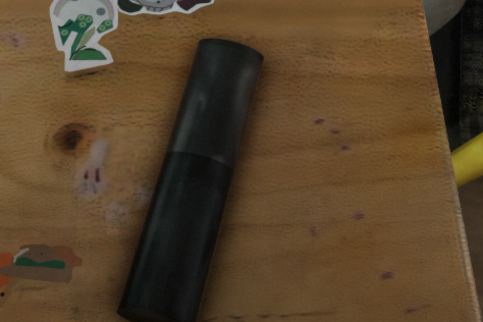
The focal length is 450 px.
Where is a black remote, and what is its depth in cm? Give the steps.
Position in the image: (218, 79)
Edges: (156, 176), (229, 195)
Span in pixels = sqrt((229 - 156)^2 + (195 - 176)^2) = 75 px
Real span: about 3.7 cm
Depth = focal length * real span / span in pixels = 450 * 3.7 / 75 = 22.2 cm
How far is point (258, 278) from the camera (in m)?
0.224
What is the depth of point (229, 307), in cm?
22.0
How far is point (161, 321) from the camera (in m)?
0.206
